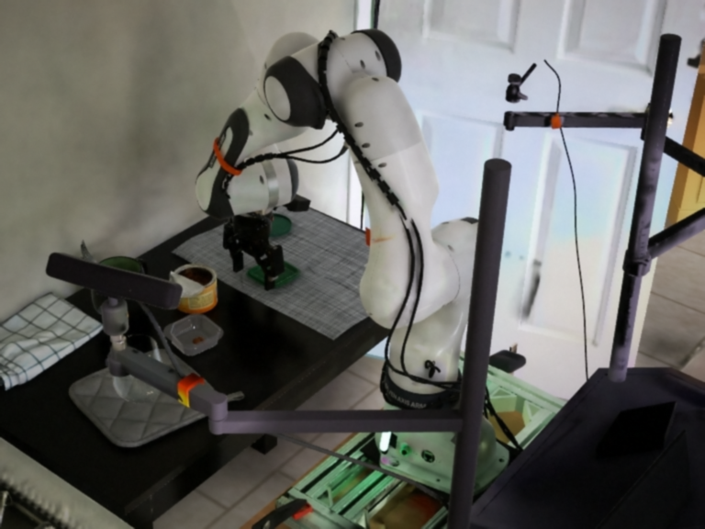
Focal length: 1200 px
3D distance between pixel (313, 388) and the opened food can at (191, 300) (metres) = 0.29
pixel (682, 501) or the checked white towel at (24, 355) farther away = checked white towel at (24, 355)
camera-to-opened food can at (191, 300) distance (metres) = 2.28
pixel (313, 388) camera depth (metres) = 2.25
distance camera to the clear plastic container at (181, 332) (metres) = 2.24
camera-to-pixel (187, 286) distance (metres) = 2.26
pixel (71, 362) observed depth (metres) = 2.17
